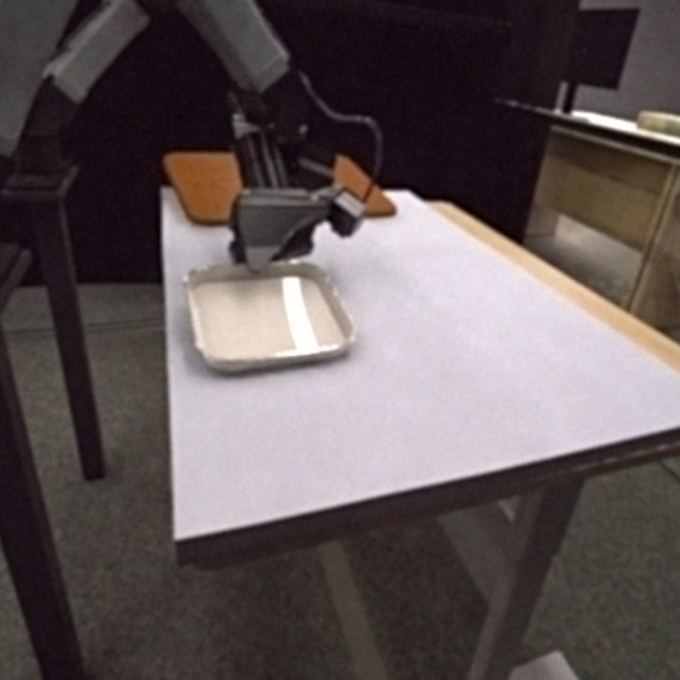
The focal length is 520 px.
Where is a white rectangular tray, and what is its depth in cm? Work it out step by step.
Location: (233, 329)
Endpoints: (191, 322), (341, 301)
Size in the image = √((341 − 191)² + (322 − 301)²) = 151 px
Real size ≈ 15.1 cm
Depth = focal length × real size ÷ size in the image = 520 × 15.1 ÷ 151 = 52.0 cm
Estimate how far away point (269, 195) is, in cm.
56.1
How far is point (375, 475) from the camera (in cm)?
36.8
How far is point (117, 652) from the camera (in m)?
0.85
